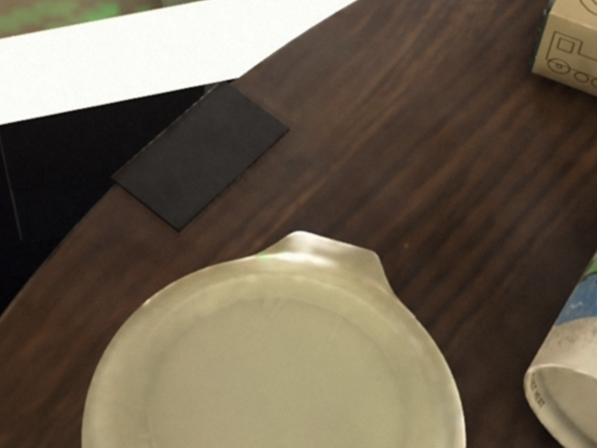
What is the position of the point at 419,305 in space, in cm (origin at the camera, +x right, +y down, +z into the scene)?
(3.4, 2.3, 45.1)

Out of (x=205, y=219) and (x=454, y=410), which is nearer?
(x=454, y=410)

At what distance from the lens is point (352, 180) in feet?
1.55

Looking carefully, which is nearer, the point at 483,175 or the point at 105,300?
the point at 105,300

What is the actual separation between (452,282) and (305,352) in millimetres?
136

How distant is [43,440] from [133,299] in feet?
0.16

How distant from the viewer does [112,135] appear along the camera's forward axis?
4.851 feet

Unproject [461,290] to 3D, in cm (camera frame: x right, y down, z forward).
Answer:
(4.7, 1.9, 45.4)

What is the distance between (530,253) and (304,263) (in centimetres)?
14.1

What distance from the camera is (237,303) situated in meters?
0.33

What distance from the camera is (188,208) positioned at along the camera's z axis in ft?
1.51

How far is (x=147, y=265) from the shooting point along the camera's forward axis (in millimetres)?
452

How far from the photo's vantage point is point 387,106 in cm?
48.7

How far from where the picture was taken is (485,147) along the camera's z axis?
1.578ft

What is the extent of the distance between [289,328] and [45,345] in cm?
12.8

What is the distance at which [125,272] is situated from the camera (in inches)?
17.73

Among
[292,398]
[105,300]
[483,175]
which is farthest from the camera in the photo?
[483,175]
